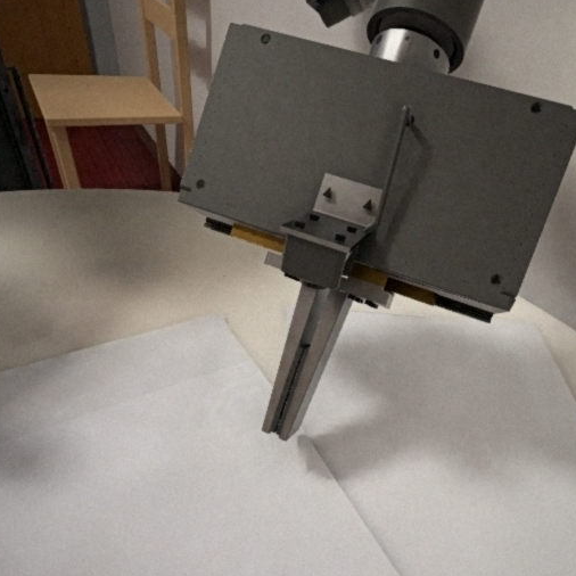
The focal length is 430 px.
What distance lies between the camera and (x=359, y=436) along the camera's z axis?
23.7 centimetres

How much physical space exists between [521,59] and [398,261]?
0.502 m

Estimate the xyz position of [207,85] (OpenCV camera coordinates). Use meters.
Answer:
(-0.249, -0.642, 1.525)

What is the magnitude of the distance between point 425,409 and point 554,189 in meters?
0.148

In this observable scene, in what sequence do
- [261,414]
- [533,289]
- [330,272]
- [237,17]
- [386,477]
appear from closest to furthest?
[330,272], [386,477], [261,414], [533,289], [237,17]

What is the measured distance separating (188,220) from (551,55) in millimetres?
451

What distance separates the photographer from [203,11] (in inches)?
55.91

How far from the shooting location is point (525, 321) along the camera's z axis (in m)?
0.337

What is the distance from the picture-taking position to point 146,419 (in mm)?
237

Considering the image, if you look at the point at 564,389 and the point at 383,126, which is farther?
the point at 564,389

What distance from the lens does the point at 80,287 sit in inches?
12.97

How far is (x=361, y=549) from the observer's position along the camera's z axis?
18.3 centimetres

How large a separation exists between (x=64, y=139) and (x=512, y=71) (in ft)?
4.069

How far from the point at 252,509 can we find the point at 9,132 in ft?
2.590

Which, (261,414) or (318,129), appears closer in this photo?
(318,129)

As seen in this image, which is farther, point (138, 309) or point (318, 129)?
point (138, 309)

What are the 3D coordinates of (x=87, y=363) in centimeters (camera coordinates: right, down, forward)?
(-11.9, 4.8, 26.8)

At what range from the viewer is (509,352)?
0.302 metres

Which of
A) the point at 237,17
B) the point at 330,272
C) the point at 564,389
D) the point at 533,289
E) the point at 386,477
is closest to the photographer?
the point at 330,272

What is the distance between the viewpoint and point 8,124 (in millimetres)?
749

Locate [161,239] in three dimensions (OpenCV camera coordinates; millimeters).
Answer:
(-107, -38, 390)

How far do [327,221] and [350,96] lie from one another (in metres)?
0.056

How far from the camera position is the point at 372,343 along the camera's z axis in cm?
30.1
